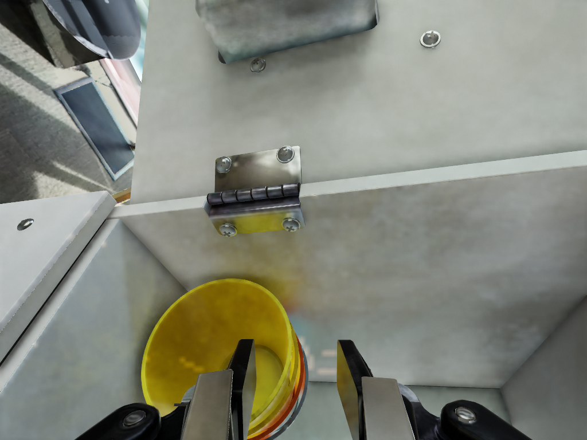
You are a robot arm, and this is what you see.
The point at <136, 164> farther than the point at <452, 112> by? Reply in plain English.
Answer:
3.8 centimetres farther.
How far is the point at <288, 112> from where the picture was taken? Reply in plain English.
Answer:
It's roughly 14.9 centimetres from the lens.
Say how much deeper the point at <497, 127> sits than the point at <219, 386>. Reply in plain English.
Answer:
4.5 centimetres, approximately.
